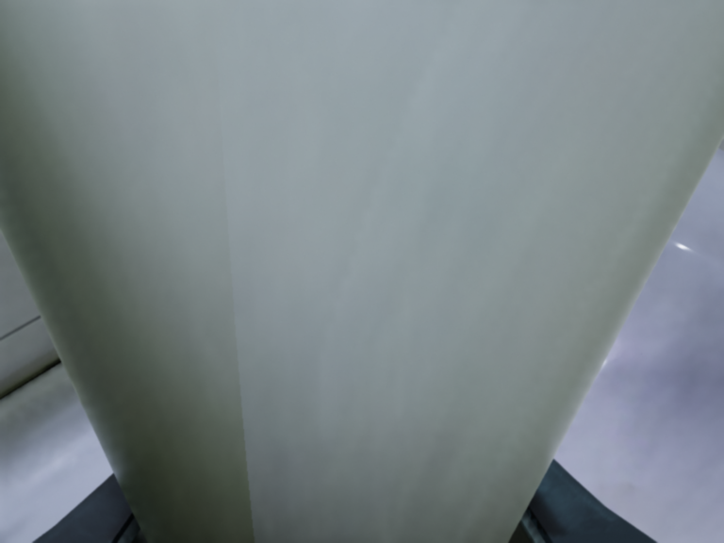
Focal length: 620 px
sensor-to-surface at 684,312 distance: 0.64 m
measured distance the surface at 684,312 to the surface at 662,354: 0.05 m
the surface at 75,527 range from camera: 0.06 m
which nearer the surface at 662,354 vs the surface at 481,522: the surface at 481,522
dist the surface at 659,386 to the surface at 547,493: 0.64 m
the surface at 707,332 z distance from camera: 0.62 m
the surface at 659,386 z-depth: 0.63 m
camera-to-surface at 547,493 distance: 0.07 m
